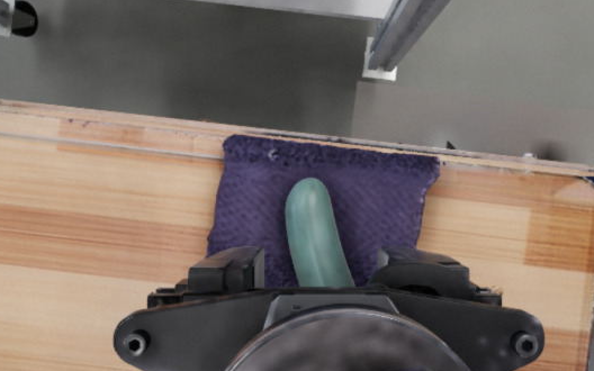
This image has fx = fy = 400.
Input: What is the depth value of the green cucumber seen at (321, 237)?
Output: As far as I can tell, the green cucumber seen at (321, 237) is 6.9 in from the camera.
Input: depth from camera for the spot at (273, 21)
Output: The distance between the lens and the spot at (273, 21) is 28.6 in.
Input: How do the spot at (187, 340) and the spot at (86, 101) compare, which is closer to the camera?
Output: Looking at the spot at (187, 340) and the spot at (86, 101), what sits nearer the lens is the spot at (187, 340).
